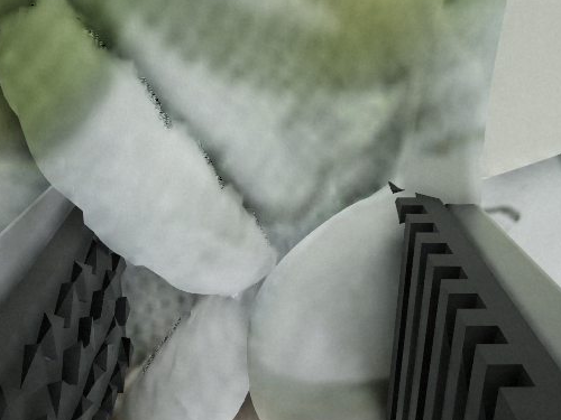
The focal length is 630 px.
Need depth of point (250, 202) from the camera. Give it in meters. 0.066 metres or so.
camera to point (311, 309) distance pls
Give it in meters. Its depth is about 0.059 metres.
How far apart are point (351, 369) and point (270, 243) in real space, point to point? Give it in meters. Close to 0.016 metres.
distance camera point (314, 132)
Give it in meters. Roughly 0.064 metres.
